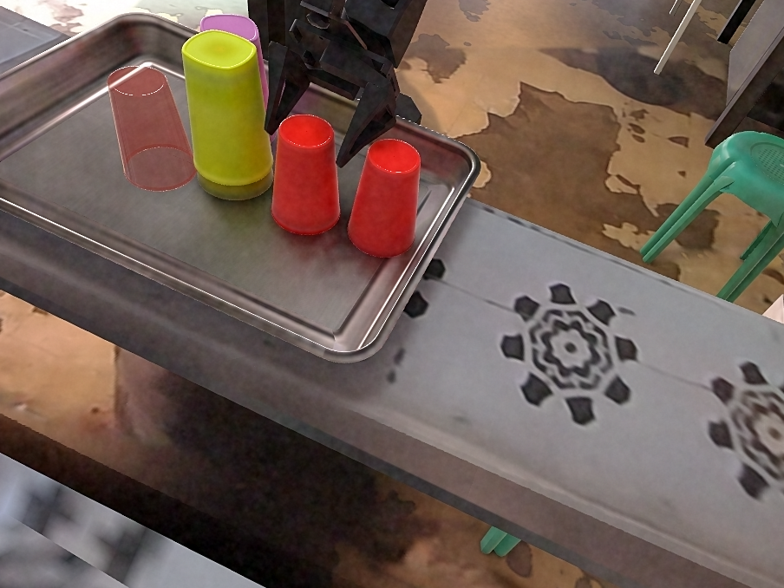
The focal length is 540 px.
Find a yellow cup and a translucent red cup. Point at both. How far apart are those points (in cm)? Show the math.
Yellow cup: at (220, 84), depth: about 47.7 cm
Translucent red cup: at (141, 110), depth: about 49.8 cm
Offset across the image: about 8.3 cm
Depth offset = 49.8 - 47.7 = 2.1 cm
Distance = sqrt(offset across the image^2 + depth offset^2) = sqrt(8.3^2 + 2.1^2) = 8.6 cm
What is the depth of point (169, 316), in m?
0.485
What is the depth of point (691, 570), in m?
0.447
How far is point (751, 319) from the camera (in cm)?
63.8
